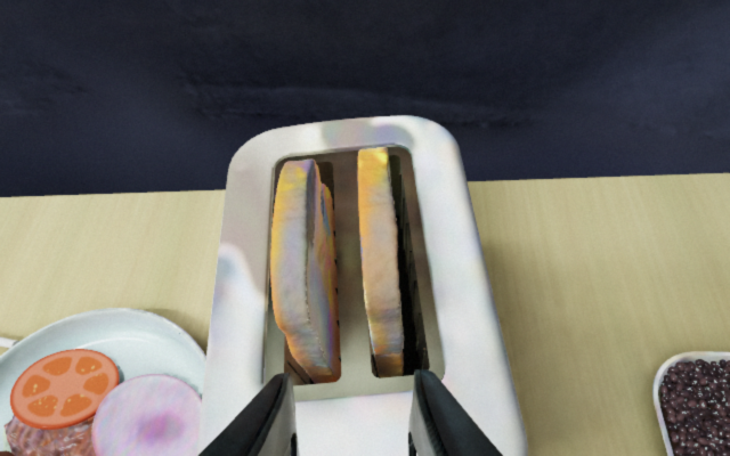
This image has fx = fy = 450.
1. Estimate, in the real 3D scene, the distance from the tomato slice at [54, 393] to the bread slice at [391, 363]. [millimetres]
roughly 272 mm
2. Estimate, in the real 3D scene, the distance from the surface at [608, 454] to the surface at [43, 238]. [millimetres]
roughly 517 mm
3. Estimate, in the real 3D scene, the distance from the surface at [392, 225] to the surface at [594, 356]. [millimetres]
roughly 261 mm
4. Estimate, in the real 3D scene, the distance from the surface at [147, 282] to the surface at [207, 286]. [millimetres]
roughly 56 mm
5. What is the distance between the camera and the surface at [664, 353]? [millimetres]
roughly 339 mm
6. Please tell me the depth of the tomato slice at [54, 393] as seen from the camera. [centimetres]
roughly 33 cm
